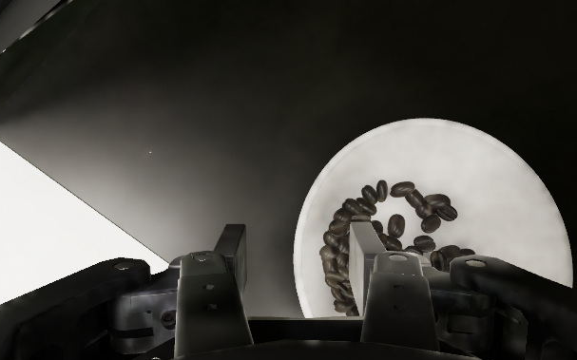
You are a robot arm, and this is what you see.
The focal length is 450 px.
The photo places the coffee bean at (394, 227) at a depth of 22.0 cm.
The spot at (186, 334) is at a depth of 6.9 cm.
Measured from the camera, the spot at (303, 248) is 19.5 cm away.
